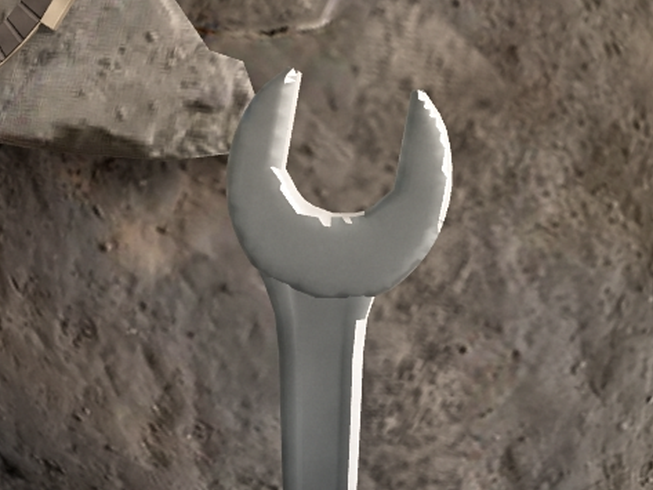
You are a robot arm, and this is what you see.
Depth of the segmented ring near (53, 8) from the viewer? Looking through the camera, the segmented ring near (53, 8) is about 12.3 centimeters away.
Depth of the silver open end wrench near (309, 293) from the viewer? Looking through the camera, the silver open end wrench near (309, 293) is about 10.4 centimeters away.
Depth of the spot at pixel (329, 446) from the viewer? Looking through the camera, the spot at pixel (329, 446) is about 11.1 centimeters away.
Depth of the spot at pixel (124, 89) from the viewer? Looking through the camera, the spot at pixel (124, 89) is about 13.4 centimeters away.
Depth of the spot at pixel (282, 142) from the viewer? Looking through the camera, the spot at pixel (282, 142) is about 9.9 centimeters away.
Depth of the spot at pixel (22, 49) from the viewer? Looking through the camera, the spot at pixel (22, 49) is about 12.8 centimeters away.
